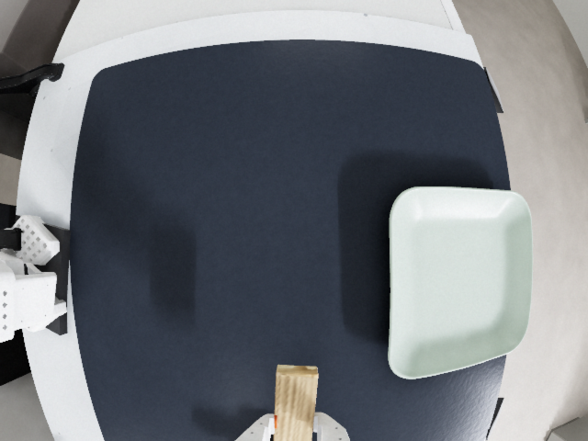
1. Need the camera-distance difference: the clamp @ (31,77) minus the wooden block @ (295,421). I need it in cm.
about 6.9 cm
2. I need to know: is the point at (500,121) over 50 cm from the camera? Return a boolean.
true
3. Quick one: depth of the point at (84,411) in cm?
about 18.3 cm
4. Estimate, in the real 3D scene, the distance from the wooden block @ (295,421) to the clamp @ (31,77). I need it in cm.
about 41.9 cm
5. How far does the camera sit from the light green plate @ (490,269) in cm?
about 18.9 cm
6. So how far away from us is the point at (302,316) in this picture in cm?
about 19.2 cm
